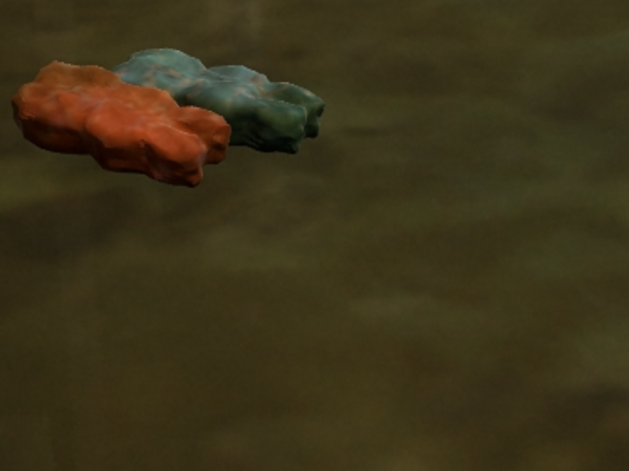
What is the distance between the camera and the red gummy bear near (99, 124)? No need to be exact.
21 centimeters
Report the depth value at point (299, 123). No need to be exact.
21 centimeters
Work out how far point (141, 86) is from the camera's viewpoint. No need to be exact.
21 centimeters
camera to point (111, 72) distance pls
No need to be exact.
22 centimeters
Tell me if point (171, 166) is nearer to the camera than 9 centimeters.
No
